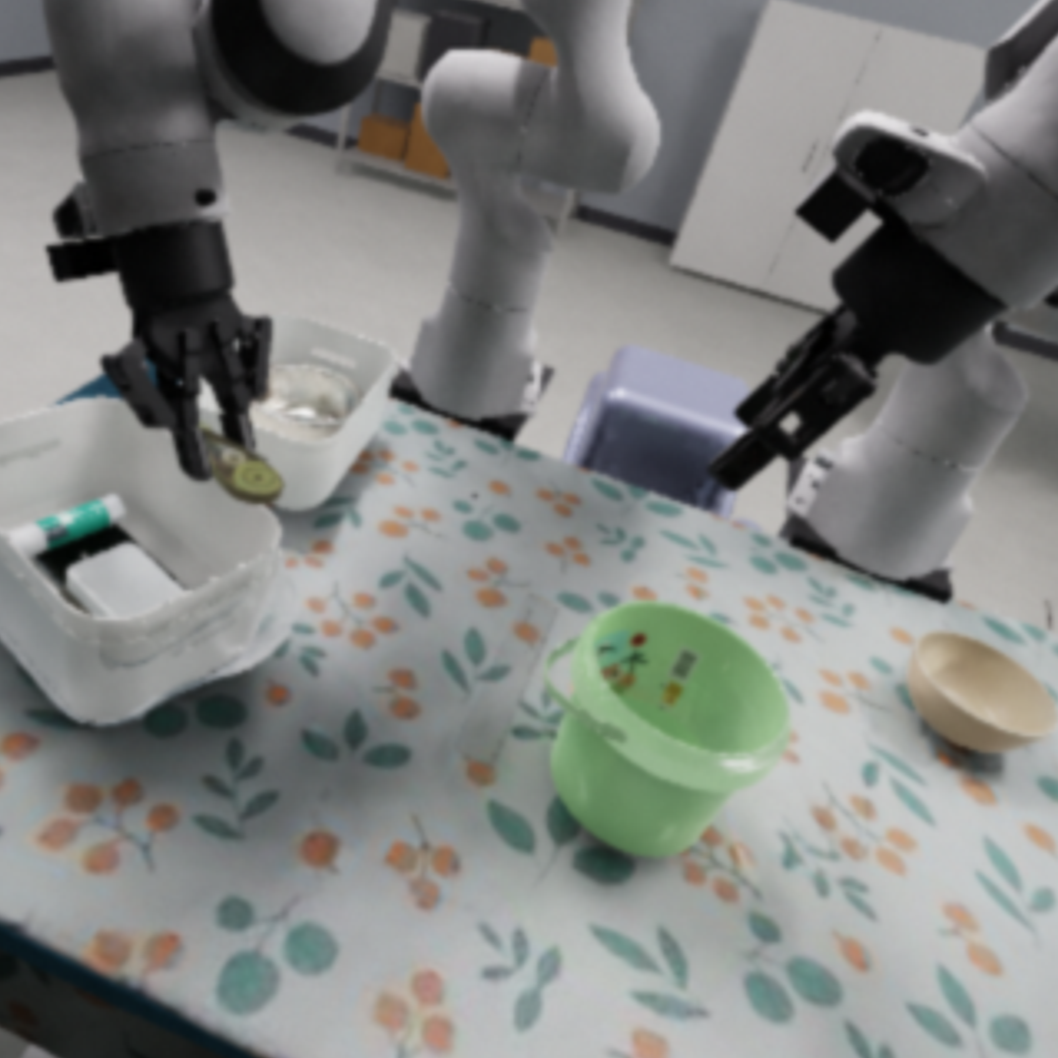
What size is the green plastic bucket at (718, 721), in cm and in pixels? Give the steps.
True size ≈ 17.4 cm
Edge pixels: (564, 800), (742, 637)
Apparent size = sqrt((742 - 564)^2 + (800 - 637)^2) = 241 px
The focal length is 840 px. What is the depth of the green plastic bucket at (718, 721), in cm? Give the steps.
Depth = focal length * true size / apparent size = 840 * 17.4 / 241 = 60.6 cm
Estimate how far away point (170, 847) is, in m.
0.525
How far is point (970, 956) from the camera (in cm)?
57.1
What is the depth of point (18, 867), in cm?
49.7
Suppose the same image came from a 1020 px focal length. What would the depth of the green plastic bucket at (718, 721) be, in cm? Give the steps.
Depth = focal length * true size / apparent size = 1020 * 17.4 / 241 = 73.6 cm
